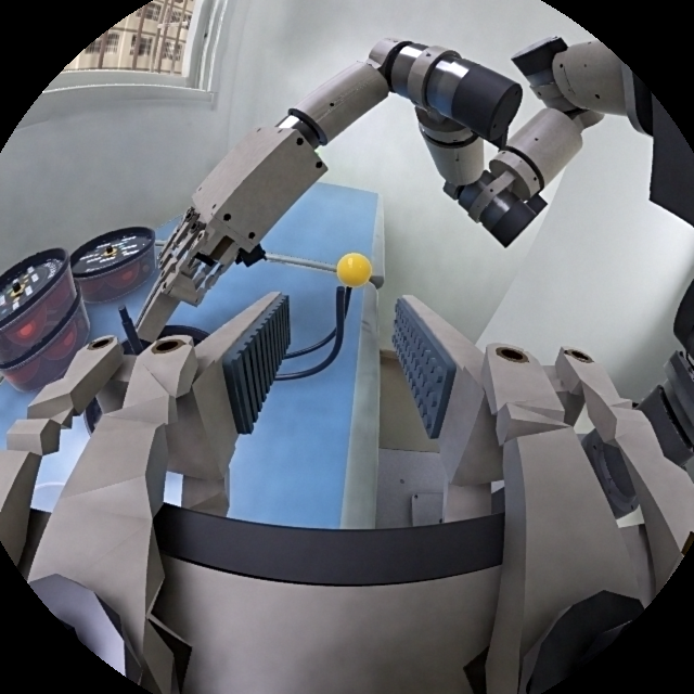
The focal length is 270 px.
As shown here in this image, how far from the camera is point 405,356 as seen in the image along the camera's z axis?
0.085m

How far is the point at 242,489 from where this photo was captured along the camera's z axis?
0.461ft

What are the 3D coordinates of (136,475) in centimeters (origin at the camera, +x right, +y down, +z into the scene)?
(-1.7, 1.0, 1.6)

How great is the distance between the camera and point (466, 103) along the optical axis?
123mm

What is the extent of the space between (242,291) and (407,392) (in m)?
1.041

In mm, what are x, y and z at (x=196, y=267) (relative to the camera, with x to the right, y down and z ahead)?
(-125, -66, 197)

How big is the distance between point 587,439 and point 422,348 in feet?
1.178

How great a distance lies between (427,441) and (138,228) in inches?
44.11

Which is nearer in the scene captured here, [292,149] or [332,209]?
[292,149]

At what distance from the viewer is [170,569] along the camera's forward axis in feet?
0.042

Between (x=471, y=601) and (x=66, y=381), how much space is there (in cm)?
5.5

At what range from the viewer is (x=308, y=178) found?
0.518 feet

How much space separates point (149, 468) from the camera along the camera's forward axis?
0.017 metres

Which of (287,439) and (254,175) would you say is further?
(287,439)

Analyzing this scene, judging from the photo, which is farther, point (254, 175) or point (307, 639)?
point (254, 175)

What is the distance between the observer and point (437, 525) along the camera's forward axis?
0.019 metres

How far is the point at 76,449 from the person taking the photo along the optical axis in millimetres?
117

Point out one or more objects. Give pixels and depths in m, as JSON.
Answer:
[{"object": "round black container", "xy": [127, 248], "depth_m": 0.241}, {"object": "closed translucent case", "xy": [56, 349], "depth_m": 0.137}]
